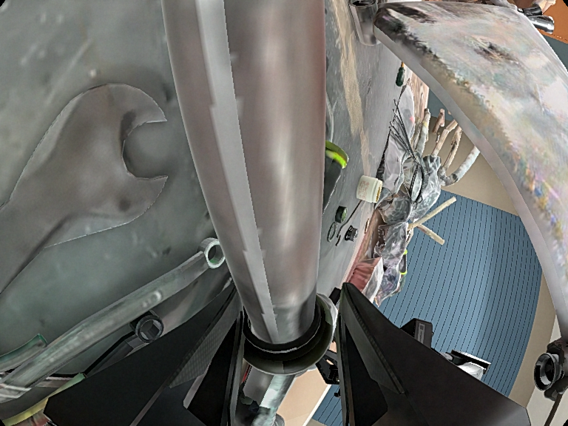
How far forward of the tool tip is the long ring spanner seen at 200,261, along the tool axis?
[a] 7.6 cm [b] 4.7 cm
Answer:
b
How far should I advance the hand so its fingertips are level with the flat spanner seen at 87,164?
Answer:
0.7 cm
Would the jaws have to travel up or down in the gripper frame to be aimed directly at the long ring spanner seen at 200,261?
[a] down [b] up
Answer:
a
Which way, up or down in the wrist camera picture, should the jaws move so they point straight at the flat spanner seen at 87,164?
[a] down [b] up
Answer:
b
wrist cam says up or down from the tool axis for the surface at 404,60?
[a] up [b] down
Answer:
a
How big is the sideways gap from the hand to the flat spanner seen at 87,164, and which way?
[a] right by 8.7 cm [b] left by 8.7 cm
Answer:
b
